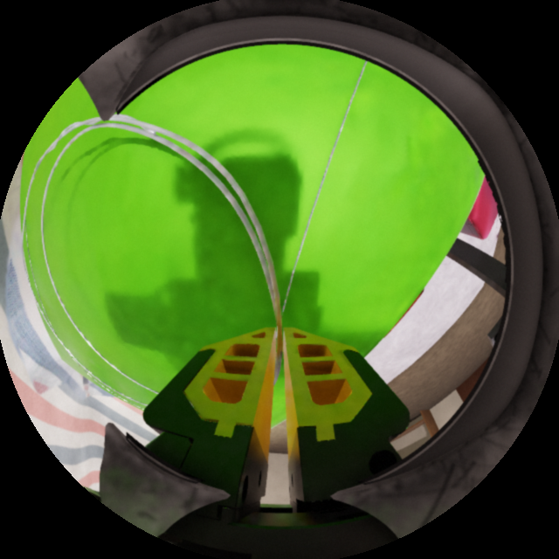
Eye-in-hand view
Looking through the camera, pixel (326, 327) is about 14.6 centimetres away.
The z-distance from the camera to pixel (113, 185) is 8.7 centimetres.
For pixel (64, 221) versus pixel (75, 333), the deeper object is pixel (75, 333).
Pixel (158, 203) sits 9.7 centimetres from the camera.
